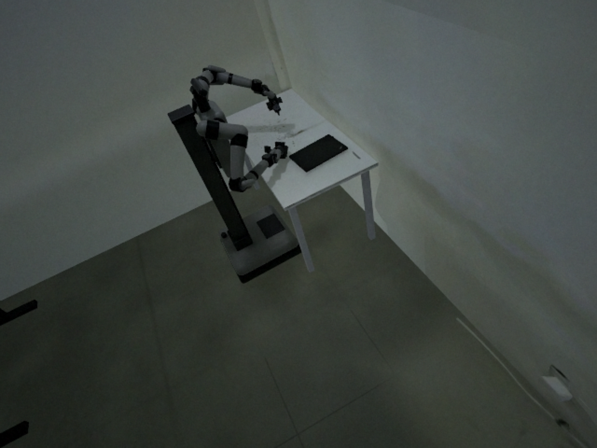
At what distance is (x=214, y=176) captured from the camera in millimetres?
2194

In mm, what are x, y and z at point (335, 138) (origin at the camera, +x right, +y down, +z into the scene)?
(234, -542, 2376)

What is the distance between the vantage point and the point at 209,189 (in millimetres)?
2229

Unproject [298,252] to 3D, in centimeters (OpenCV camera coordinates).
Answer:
(0.3, 20.1, 264.1)

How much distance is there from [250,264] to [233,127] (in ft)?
3.210

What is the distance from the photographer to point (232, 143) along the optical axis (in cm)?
191.8

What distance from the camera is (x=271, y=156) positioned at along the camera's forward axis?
2.155m

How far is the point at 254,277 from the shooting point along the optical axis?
8.484 ft

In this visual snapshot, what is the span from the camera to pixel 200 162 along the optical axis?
2.100 m

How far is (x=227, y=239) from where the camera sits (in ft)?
8.881

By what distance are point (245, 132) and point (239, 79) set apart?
1.765ft

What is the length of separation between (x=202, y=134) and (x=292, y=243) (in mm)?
999

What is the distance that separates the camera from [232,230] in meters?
2.501

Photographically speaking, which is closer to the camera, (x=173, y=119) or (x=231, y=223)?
(x=173, y=119)

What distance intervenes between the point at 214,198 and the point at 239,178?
0.402 metres

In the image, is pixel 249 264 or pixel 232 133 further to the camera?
pixel 249 264

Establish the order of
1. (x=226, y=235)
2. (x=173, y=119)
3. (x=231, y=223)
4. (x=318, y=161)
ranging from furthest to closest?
(x=226, y=235), (x=231, y=223), (x=318, y=161), (x=173, y=119)
